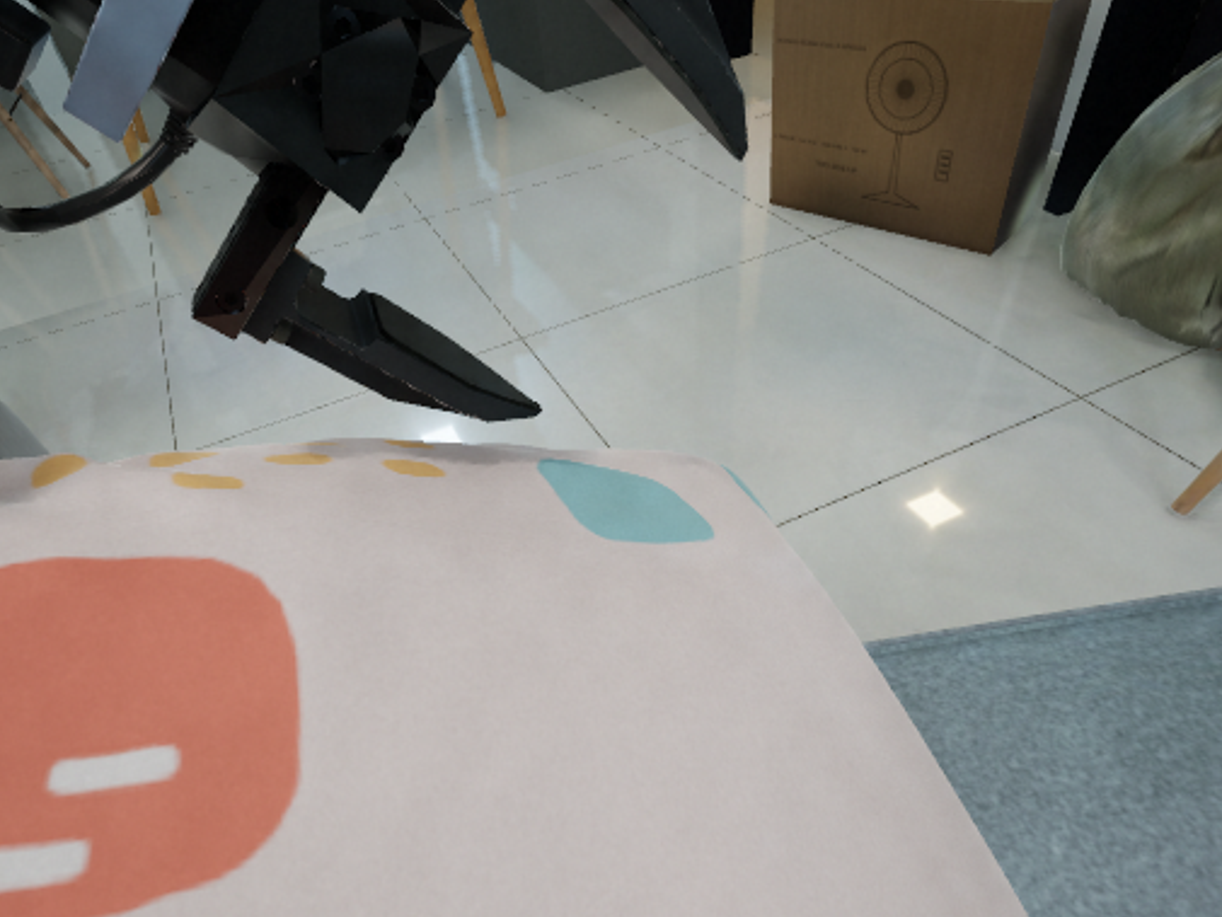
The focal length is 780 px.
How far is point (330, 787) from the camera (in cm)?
13.2
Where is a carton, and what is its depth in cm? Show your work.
Location: (961, 129)
Edges: (772, 32), (1064, 100)
Size in pixels = √((1064 - 772)² + (100 - 32)²) = 300 px
Real size ≈ 49.0 cm
Distance = focal length × real size / size in pixels = 780 × 49.0 / 300 = 127.4 cm
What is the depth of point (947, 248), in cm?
138.8
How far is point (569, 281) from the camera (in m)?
1.477
